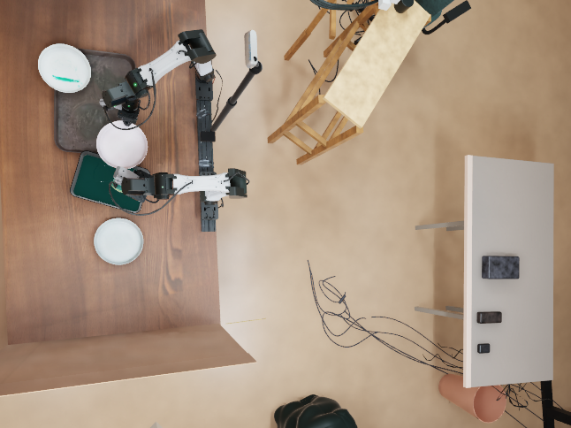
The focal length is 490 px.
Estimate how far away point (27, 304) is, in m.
1.87
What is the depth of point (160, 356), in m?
1.48
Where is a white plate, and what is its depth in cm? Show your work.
Location: (113, 250)
Edge pixels: (118, 218), (118, 264)
Apparent size = 264 - 218 = 46 px
Actual size ≈ 18.2 cm
Depth = focal length * actual size / apparent size = 490 * 18.2 / 46 = 193.9 cm
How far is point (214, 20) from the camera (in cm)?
289.1
